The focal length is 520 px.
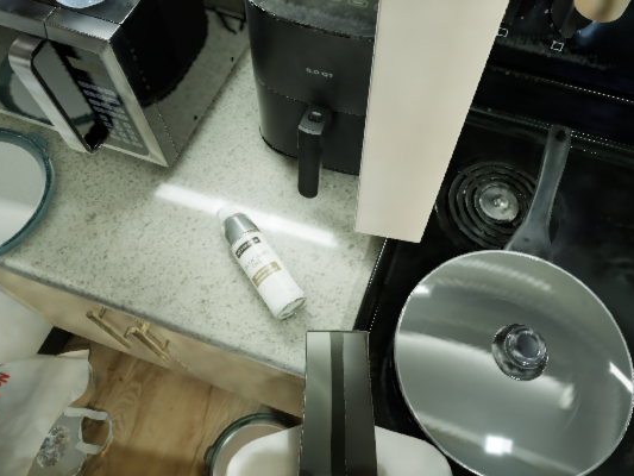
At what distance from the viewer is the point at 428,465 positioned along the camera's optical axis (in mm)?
83

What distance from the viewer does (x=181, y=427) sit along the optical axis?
151.1 centimetres

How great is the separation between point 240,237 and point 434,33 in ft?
2.25

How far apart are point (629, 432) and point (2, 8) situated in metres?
0.92

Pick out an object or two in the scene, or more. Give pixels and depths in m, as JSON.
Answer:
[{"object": "glass pan lid", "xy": [562, 407], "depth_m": 0.547}, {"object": "open cabinet door", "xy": [419, 94], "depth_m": 0.096}, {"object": "white plastic bag", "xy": [8, 425], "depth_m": 1.246}]

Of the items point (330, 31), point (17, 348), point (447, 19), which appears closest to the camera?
point (447, 19)

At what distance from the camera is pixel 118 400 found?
5.088 ft

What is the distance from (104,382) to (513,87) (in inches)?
54.50

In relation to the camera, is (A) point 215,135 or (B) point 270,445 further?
(A) point 215,135

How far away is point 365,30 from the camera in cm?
60.5

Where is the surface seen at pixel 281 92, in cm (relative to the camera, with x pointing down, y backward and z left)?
(-20.3, -73.2, 4.9)

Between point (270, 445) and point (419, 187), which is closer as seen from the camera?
point (270, 445)

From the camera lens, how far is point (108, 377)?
62.27 inches

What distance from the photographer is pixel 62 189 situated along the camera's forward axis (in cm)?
86.1

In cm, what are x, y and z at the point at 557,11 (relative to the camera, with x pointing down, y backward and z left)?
(-27.9, -63.7, -29.6)

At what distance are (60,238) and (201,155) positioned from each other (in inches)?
9.99

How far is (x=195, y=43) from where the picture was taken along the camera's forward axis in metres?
0.80

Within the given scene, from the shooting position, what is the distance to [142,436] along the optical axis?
1.50 m
